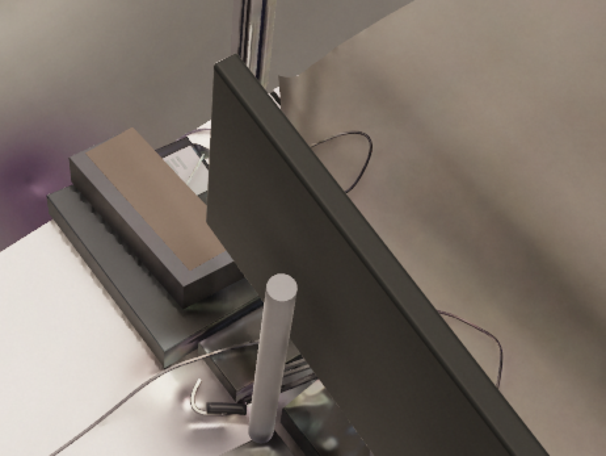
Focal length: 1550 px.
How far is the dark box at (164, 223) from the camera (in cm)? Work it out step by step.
Real span ~ 25.4 cm
Opposite edges: (95, 144), (222, 289)
Span in the image = sqrt((222 - 95)**2 + (289 - 144)**2) = 193 px
Depth = focal length * real span / span in the image = 1550 * 25.4 / 193 = 204.0 cm
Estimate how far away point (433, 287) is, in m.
2.068
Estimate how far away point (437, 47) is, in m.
2.263
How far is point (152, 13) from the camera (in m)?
3.199
